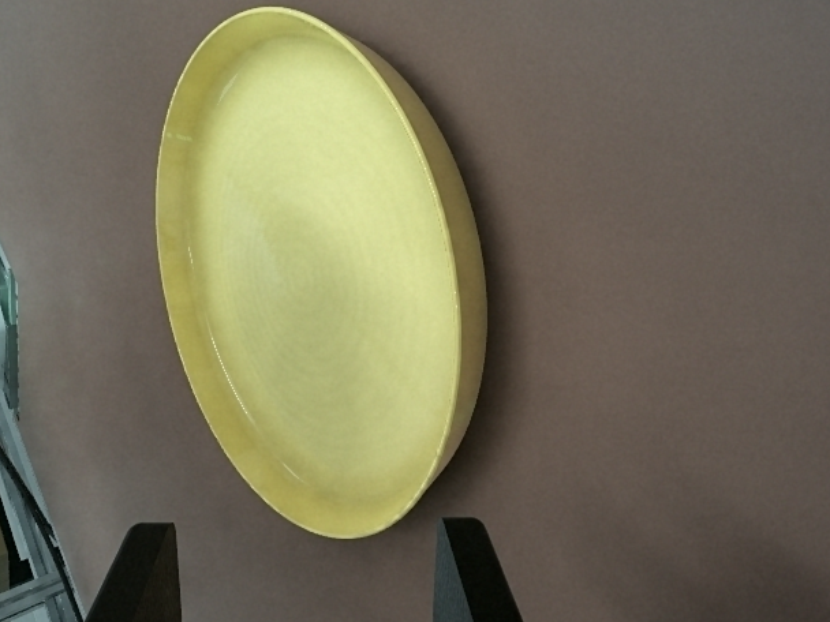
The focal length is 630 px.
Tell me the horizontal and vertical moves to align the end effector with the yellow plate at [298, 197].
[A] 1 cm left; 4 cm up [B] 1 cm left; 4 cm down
[A] 1 cm left; 4 cm up
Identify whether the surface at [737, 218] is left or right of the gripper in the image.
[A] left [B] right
[B] right
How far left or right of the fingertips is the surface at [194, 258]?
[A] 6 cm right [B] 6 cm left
[B] 6 cm left
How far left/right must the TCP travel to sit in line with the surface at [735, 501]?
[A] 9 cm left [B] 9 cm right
[B] 9 cm right
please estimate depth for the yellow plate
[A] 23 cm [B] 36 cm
[A] 23 cm
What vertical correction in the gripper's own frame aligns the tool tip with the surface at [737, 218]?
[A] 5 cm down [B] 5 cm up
[B] 5 cm up
